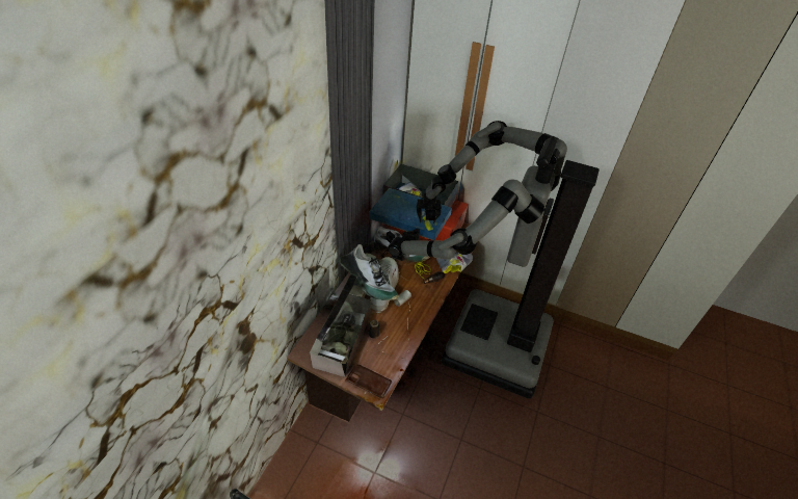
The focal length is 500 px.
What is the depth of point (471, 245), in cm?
187.1
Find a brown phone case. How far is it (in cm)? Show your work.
Location: (360, 377)
Opposite edges: (352, 371), (387, 390)
Span in pixels = √((387 - 352)² + (390 - 371)²) = 40 px
True span ≈ 15.9 cm
Distance = focal length × true span / span in pixels = 500 × 15.9 / 40 = 198.8 cm
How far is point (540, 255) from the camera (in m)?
2.149
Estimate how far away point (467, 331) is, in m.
2.594
